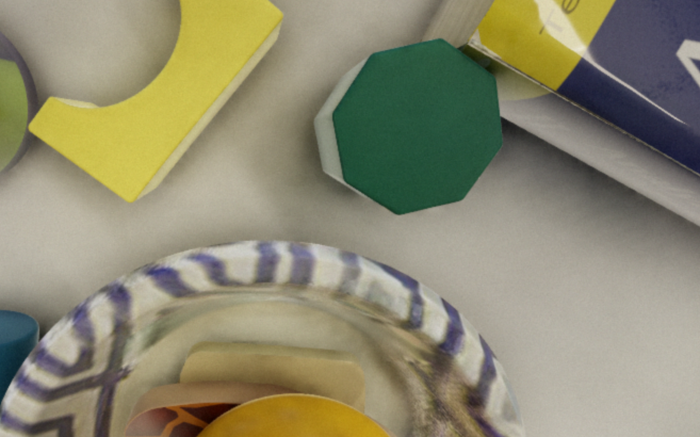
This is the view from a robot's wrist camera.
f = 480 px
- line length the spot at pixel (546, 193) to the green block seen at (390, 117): 0.080 m.
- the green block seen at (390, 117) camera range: 0.110 m.
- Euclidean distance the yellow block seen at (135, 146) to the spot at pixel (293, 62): 0.055 m.
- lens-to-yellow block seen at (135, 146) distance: 0.110 m.
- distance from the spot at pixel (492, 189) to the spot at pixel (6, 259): 0.156 m.
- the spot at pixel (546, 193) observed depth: 0.167 m.
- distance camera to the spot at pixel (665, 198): 0.159 m.
